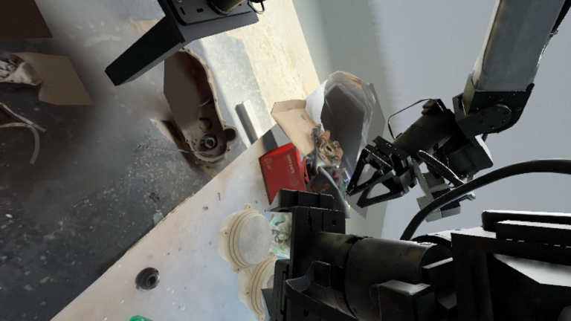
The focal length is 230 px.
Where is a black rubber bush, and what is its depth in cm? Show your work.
Location: (144, 277)
Edges: (147, 267), (147, 291)
Span in pixels = 291 - 267 = 24 px
Physical span ~ 2.9 cm
Distance = focal length * physical span / span in pixels = 230 * 2.9 / 24 = 27.8 cm
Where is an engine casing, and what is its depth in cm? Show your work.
Location: (204, 117)
Edges: (173, 116), (219, 96)
Span in pixels = sqrt((219 - 173)**2 + (116 - 96)**2) = 50 px
Physical span ~ 16.7 cm
Distance = focal length * physical span / span in pixels = 230 * 16.7 / 50 = 76.8 cm
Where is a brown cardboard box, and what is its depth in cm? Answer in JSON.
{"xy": [288, 120], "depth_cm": 53.6}
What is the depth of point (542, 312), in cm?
6.9
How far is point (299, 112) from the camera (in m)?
0.597
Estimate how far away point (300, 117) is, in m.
0.580
